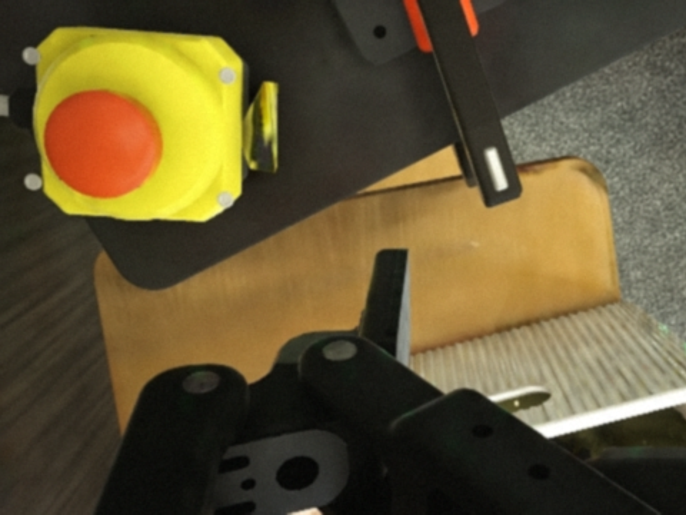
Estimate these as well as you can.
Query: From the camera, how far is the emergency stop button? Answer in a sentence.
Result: Measured from the camera, the emergency stop button is 10.9 inches away.
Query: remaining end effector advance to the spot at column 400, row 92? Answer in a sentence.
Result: The axial distance from the jaws to the spot at column 400, row 92 is 7.6 inches.
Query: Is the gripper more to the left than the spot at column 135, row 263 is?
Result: No
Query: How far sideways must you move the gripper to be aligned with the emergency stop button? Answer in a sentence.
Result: Relative to the jaws, the side-to-side position of the emergency stop button is 5.8 inches to the left.
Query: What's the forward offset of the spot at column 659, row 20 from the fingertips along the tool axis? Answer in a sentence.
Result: The fingertips would draw level with the spot at column 659, row 20 after a forward move of 8.1 inches.
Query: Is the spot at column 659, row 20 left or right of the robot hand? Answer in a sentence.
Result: Relative to the gripper, the spot at column 659, row 20 is on the right.
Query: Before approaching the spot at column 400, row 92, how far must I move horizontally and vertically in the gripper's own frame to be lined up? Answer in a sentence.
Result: To center the spot at column 400, row 92 on the tool axis, the gripper moves 2.3 inches to the left and 0.5 inches down.
